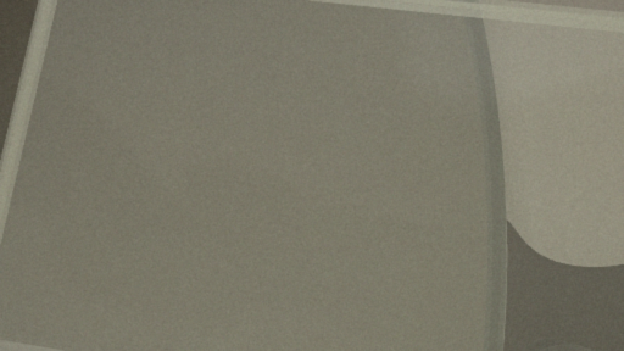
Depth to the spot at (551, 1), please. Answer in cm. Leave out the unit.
51.3

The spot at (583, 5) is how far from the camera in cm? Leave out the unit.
50.7

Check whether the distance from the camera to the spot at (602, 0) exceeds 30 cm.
Yes

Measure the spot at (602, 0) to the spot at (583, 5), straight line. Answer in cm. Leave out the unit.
1.0

